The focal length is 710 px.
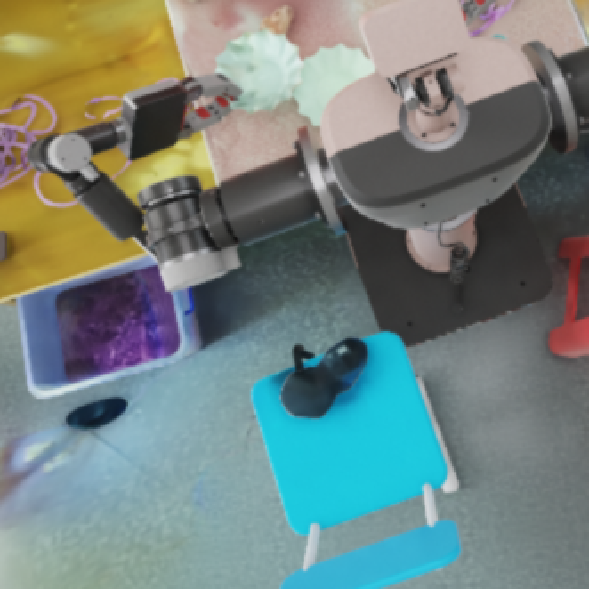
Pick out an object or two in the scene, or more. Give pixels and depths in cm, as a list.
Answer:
- blue chair [317, 456]: 177.6 cm
- plastic tub [40, 317]: 217.0 cm
- pale green fluted dish [260, 56]: 147.7 cm

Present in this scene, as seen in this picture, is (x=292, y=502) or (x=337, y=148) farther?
(x=292, y=502)

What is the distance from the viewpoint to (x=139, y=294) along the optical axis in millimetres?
2186

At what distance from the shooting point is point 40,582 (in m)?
2.339

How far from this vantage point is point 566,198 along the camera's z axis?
2.086 metres

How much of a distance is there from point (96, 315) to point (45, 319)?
0.143 meters

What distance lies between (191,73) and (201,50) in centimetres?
5.8

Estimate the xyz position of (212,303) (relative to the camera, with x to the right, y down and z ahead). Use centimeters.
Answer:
(-25.5, 2.4, 229.5)

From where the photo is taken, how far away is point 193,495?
2.261 m

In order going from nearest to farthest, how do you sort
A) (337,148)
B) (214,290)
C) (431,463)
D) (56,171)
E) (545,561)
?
(337,148) < (56,171) < (431,463) < (545,561) < (214,290)

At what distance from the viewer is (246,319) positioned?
2.268 metres

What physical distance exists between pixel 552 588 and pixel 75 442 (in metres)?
1.468

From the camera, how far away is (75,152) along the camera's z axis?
3.768 feet

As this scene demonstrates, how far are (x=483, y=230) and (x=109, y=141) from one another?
3.439ft

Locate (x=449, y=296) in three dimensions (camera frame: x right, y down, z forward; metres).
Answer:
(0.417, 0.005, 1.898)

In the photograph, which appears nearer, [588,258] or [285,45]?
[285,45]

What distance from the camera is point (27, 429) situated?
2388mm

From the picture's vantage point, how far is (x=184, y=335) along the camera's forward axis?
2.009 meters
